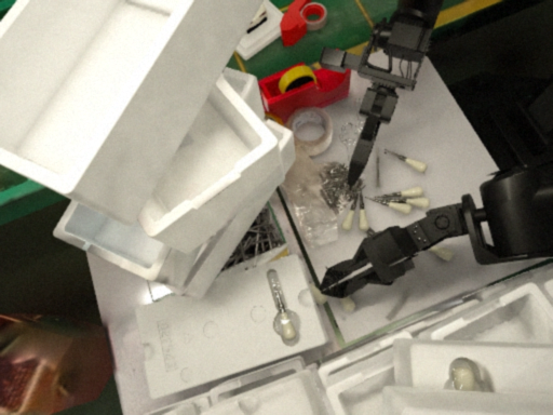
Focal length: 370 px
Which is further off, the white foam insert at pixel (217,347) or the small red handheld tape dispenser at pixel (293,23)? the small red handheld tape dispenser
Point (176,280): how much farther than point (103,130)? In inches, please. 9.6 inches
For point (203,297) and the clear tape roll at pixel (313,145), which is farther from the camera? the clear tape roll at pixel (313,145)
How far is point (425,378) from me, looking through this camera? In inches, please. 16.3 inches
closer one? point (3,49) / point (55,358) point (3,49)
